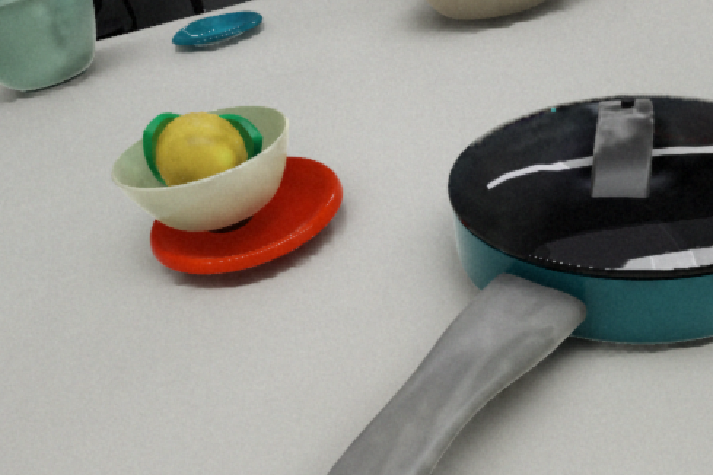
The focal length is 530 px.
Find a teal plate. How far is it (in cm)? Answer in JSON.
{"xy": [235, 22], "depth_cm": 60.1}
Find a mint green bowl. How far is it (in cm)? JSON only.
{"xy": [56, 40], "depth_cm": 53.1}
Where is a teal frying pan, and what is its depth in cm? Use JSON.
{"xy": [497, 328], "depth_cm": 14.3}
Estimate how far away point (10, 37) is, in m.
0.51
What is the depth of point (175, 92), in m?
0.46
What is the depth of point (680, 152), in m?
0.16
